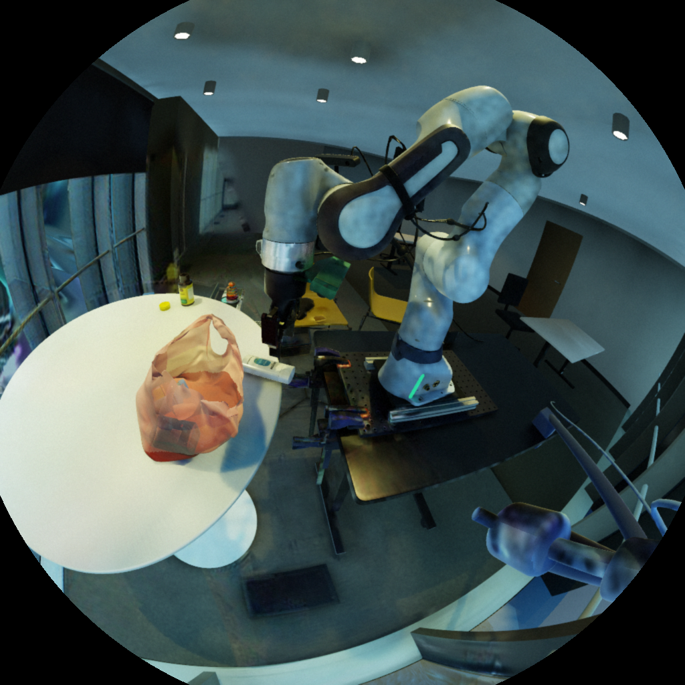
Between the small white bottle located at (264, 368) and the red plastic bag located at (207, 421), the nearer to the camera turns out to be the red plastic bag.
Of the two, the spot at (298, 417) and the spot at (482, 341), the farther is the spot at (298, 417).
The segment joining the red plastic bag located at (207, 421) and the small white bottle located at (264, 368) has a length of 22.0 cm.
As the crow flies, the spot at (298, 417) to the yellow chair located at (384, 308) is 98.1 cm.
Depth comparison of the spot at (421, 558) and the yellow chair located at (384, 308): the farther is the yellow chair located at (384, 308).
